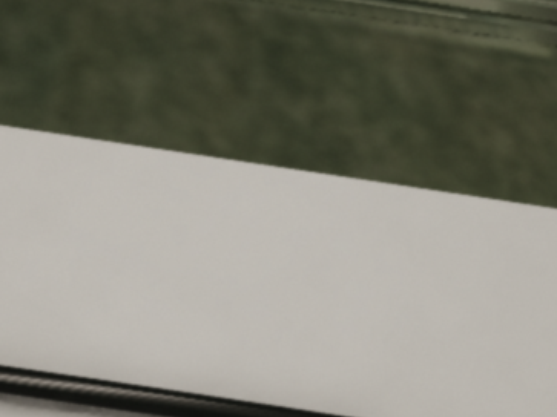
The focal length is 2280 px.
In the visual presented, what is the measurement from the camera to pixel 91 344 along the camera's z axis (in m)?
0.48

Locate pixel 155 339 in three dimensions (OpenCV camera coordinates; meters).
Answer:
(-0.026, 0.028, 0.480)

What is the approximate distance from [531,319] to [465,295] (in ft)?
0.05

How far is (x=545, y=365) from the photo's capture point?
0.48 meters

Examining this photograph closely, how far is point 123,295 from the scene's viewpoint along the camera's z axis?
487mm

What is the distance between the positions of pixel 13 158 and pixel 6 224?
19 millimetres

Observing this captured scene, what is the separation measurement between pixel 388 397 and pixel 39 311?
0.08m

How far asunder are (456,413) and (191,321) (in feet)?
0.19

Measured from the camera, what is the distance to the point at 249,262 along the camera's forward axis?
0.49 meters

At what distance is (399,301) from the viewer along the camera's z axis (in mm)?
490

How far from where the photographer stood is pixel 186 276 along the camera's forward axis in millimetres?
491

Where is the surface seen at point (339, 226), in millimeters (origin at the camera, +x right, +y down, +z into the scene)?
(13, 4, 503)

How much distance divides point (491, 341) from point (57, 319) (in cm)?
9.2

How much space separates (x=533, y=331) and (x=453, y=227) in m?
0.03

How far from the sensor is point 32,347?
1.564 feet

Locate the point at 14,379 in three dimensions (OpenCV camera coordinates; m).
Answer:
(-0.054, 0.035, 0.463)

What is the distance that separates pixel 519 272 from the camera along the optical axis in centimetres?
49.7

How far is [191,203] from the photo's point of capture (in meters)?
0.51
